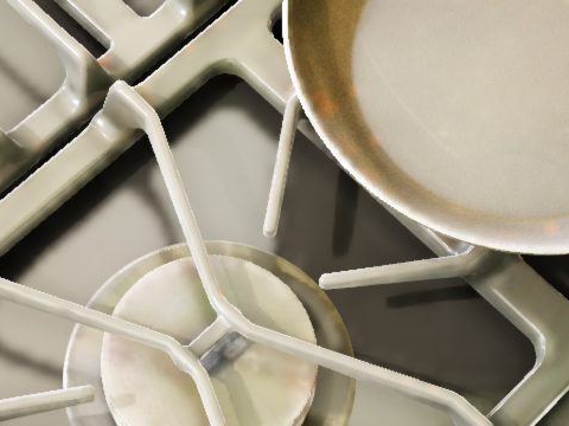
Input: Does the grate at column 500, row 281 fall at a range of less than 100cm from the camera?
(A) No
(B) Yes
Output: B
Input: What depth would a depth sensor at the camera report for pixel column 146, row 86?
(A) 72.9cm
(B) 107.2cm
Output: A
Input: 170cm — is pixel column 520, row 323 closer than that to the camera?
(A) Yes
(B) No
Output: A
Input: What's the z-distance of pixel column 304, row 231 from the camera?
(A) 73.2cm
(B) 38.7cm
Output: A
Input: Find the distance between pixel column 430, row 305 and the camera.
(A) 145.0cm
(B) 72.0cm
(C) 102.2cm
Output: B
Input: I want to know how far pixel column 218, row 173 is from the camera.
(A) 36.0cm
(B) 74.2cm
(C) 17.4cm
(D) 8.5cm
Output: B
